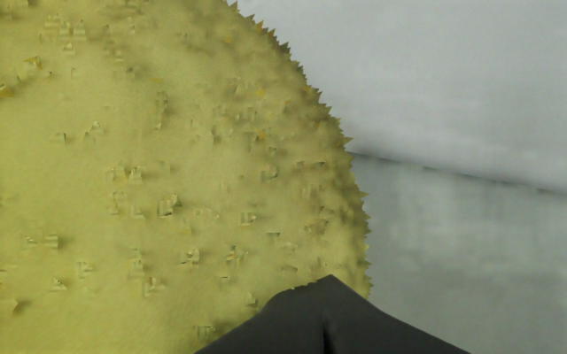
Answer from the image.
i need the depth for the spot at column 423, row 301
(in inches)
It's about 7.6 in away.
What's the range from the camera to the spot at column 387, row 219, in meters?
0.226 m or so.
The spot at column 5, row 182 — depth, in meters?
The spot at column 5, row 182 sits about 0.062 m away.
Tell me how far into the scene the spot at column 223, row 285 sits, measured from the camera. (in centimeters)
Maybe 7.2 cm.
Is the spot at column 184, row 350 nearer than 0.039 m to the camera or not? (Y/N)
N
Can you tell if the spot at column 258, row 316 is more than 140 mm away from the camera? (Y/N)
N
